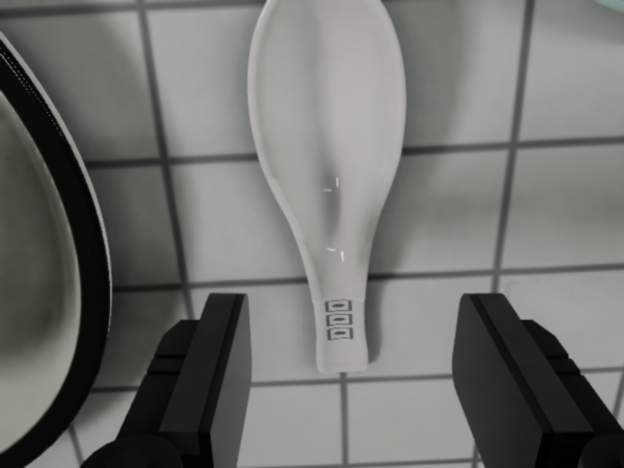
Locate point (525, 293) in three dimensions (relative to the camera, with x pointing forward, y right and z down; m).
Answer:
(0.165, 0.066, 0.019)

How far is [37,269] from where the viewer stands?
0.151m

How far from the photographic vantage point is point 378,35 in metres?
0.110

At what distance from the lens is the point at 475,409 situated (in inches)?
3.71

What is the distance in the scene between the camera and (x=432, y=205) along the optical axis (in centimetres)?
15.2

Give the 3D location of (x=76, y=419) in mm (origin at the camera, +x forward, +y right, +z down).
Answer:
(185, -82, 65)

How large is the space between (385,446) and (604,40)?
14.5cm

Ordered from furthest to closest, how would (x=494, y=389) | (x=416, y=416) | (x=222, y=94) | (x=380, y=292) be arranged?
(x=416, y=416)
(x=380, y=292)
(x=222, y=94)
(x=494, y=389)

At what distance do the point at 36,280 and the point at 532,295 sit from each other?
0.486ft

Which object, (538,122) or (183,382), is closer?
(183,382)

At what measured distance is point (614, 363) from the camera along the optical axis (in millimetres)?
176

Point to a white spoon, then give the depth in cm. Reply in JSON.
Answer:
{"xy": [316, 97], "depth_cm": 13.4}

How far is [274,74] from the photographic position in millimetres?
120

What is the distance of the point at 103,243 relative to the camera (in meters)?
0.133

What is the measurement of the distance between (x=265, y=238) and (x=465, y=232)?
0.059 metres

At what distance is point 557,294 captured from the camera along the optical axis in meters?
0.165

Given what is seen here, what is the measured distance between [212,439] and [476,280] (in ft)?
0.373

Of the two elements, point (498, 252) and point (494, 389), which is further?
point (498, 252)
